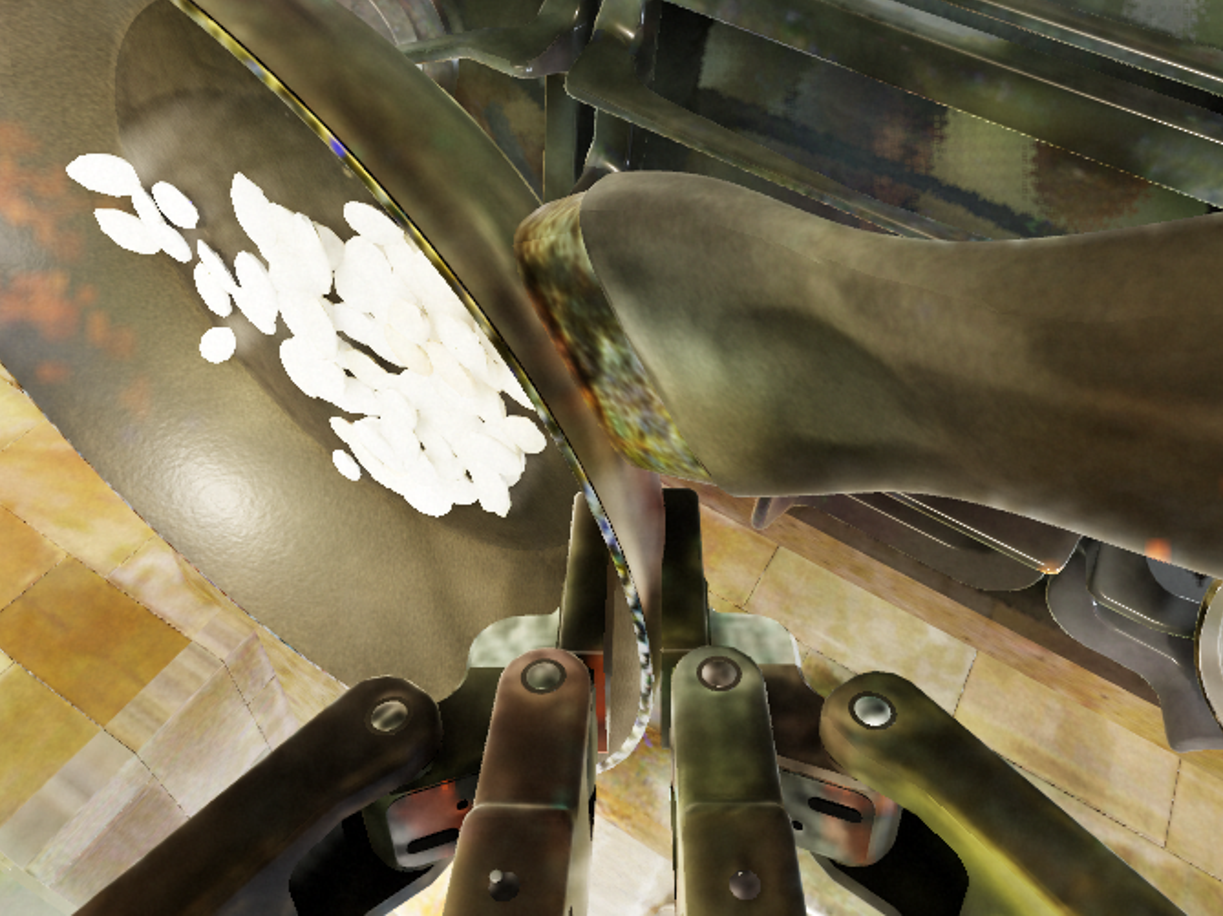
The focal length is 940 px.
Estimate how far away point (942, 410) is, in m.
0.070
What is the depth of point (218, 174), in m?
0.199
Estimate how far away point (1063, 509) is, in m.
0.066
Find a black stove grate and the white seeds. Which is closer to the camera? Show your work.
Black stove grate: at (878, 46), depth ≈ 26.0 cm
White seeds: at (372, 271), depth ≈ 18.4 cm
Comparison: 18.4 < 26.0
Closer to the camera: white seeds
